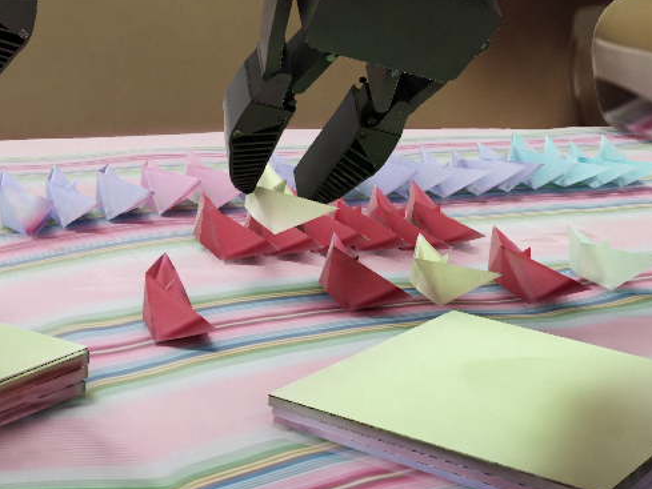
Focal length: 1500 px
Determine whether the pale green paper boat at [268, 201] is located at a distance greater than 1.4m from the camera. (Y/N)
N
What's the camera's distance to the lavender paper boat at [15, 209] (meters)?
0.847
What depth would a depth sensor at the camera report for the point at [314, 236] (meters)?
0.842
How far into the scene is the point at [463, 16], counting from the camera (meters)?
0.637
